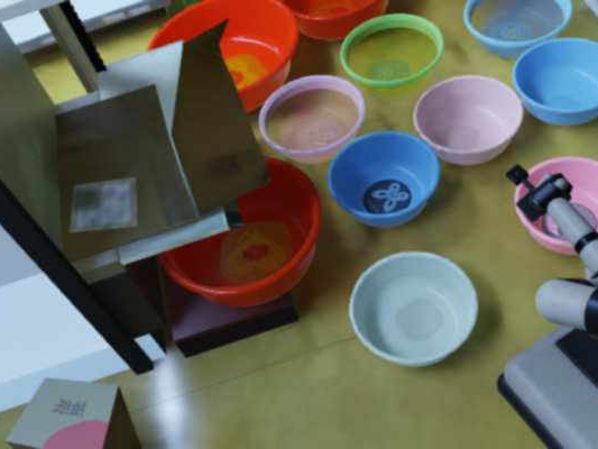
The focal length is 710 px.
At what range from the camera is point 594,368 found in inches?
64.68

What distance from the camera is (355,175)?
237.7 cm

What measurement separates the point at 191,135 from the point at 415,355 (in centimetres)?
86.7

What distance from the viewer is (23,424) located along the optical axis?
1.720 metres

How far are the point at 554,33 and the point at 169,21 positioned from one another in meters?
1.451

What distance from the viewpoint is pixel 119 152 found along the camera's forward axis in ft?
6.443

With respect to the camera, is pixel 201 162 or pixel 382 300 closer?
pixel 201 162

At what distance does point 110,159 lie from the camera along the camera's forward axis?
1.952m

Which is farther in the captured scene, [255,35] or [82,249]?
[255,35]

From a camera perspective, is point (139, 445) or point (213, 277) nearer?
point (139, 445)

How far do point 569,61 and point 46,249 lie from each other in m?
1.838

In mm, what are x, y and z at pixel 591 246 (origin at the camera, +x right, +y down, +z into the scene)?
(646, 48, 1567)

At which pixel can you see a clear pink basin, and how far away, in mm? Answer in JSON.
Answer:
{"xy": [304, 117], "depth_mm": 2612}

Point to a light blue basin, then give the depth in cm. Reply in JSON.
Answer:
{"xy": [564, 84], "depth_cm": 245.4}

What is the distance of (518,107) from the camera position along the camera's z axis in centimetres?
228.0

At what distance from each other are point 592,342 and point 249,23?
6.132 feet

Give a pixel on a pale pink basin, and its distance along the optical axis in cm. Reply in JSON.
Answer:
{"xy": [453, 104], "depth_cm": 246.7}

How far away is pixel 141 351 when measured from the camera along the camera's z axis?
205.2 cm

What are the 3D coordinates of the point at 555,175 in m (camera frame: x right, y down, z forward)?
(0.623, -0.118, 1.723)

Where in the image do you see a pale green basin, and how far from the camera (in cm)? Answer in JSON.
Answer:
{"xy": [406, 319], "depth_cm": 204.7}

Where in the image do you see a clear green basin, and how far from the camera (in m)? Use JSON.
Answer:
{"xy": [385, 46], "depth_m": 2.729}

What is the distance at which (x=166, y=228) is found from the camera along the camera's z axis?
1770 mm
